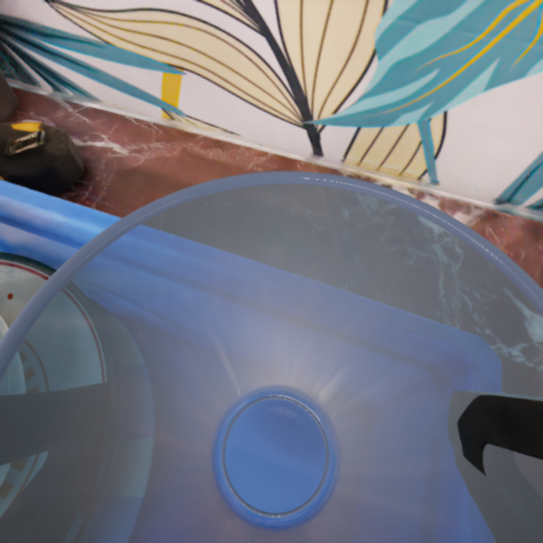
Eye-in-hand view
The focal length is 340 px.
point (180, 137) camera depth: 0.318 m
point (48, 34) camera depth: 0.324 m
point (421, 44) camera depth: 0.231 m
point (271, 164) camera depth: 0.302 m
point (534, 261) camera depth: 0.255 m
point (471, 223) camera depth: 0.271 m
